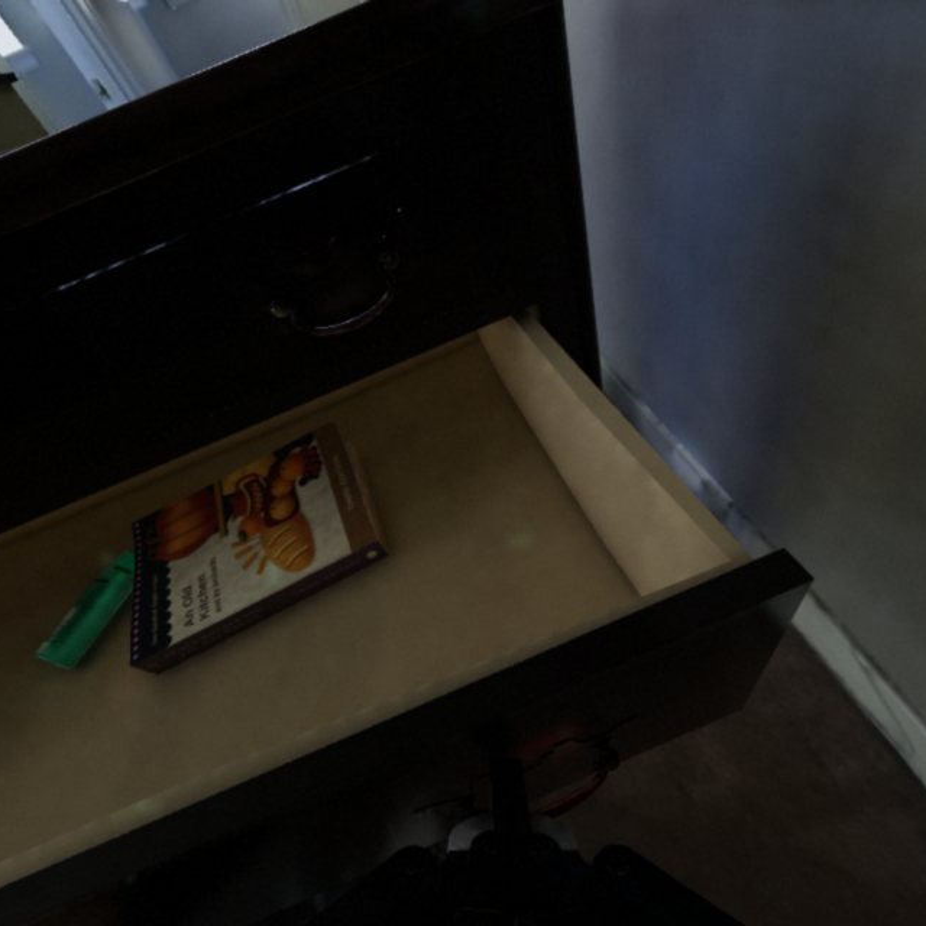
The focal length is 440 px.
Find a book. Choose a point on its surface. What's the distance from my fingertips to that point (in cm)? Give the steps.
Where the fingertips would meet: at (505, 785), depth: about 15.8 cm
Book: at (258, 560), depth: about 34.7 cm
Forward = object depth - fingertip depth = 34.7 - 15.8 = 18.9 cm
Right of the fingertips: about -18.3 cm
Down from the fingertips: about -3.9 cm
Straight-line distance = sqrt(forward^2 + right^2 + down^2) = sqrt(18.9^2 + (-18.3)^2 + (-3.9)^2) = 26.6 cm
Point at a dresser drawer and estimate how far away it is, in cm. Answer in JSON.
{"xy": [77, 395], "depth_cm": 23.5}
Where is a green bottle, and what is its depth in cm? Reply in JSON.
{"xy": [113, 582], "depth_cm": 39.3}
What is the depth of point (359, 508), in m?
0.35
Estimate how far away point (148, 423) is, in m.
0.26
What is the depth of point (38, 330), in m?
0.21
